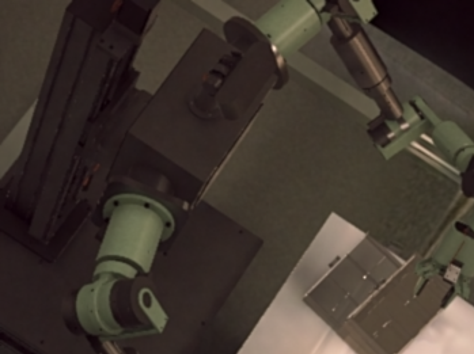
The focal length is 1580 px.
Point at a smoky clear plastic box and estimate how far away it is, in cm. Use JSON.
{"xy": [361, 288], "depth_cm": 346.0}
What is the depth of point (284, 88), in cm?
434.8
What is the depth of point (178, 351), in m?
3.572
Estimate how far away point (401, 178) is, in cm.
436.0
